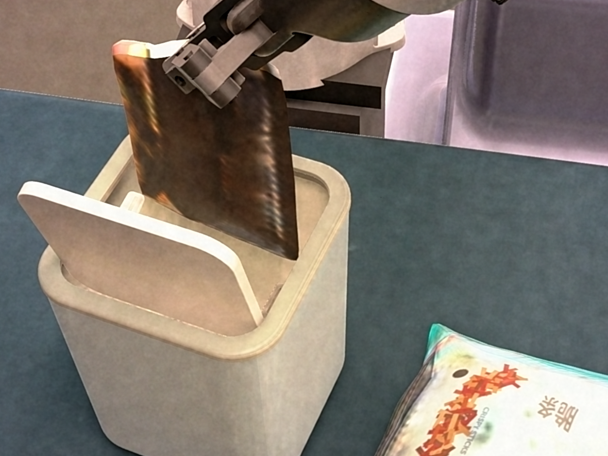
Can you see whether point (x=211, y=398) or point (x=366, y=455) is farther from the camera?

Point (x=366, y=455).

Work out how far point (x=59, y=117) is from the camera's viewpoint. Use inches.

Roughly 38.1in.

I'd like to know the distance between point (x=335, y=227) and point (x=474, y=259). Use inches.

Roughly 8.6in.

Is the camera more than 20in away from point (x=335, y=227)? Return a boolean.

True

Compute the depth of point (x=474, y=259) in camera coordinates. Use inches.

Roughly 34.0in.

